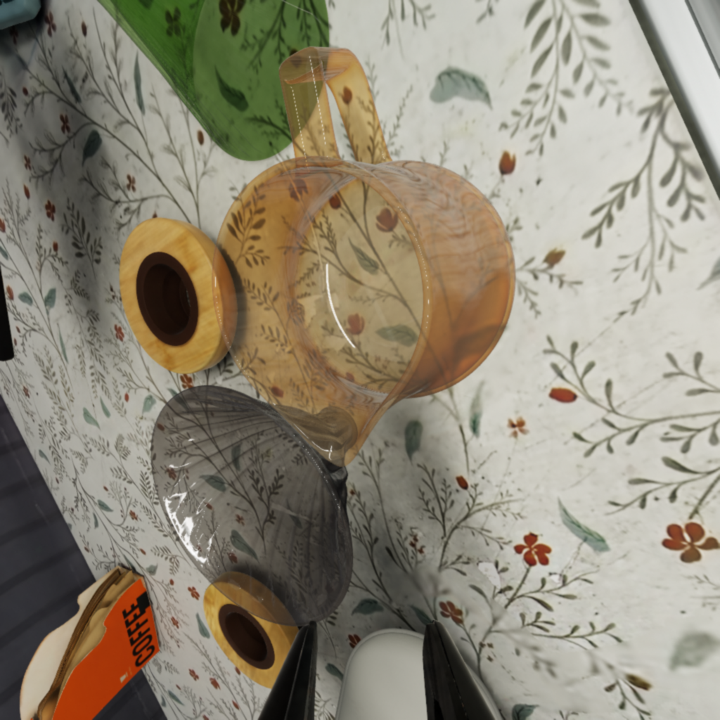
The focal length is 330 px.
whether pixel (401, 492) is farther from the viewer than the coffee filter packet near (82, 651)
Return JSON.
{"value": false}
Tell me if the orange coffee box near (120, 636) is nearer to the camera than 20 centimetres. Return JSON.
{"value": false}
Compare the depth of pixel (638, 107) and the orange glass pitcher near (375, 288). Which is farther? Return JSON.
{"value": "orange glass pitcher near (375, 288)"}
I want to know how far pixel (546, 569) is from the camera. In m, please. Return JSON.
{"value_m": 0.176}
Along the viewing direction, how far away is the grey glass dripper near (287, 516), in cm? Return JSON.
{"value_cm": 18.1}
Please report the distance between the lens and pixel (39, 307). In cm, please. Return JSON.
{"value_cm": 35.7}
